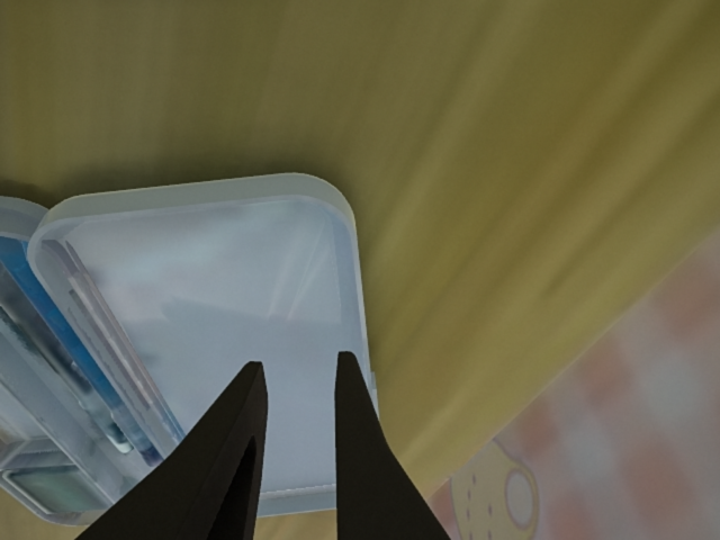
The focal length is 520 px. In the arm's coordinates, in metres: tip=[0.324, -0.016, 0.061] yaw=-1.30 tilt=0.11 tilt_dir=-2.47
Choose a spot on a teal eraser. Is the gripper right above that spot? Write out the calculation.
Teal eraser: pixel (36, 485)
Spot straight below the gripper: (309, 212)
Offset right in the picture ~ -0.140 m
Offset up in the picture ~ -0.151 m
Picture right, in the arm's axes = (cos(yaw), sin(yaw)) = (cos(-1.30), sin(-1.30)) = (0.267, -0.964)
Picture up, in the arm's axes = (-sin(yaw), cos(yaw)) = (0.964, 0.267)
Move = offset right * picture right + offset up * picture up = -0.140 * (0.267, -0.964) + (-0.151) * (0.964, 0.267) = (-0.183, 0.095) m
Goal = tip + move = (0.324, -0.016) + (-0.183, 0.095) = (0.141, 0.079) m
Length of the move = sqrt((-0.183)**2 + 0.095**2) = 0.206 m
Lined up (within 0.02 m)? 0.206 >= 0.02, so no
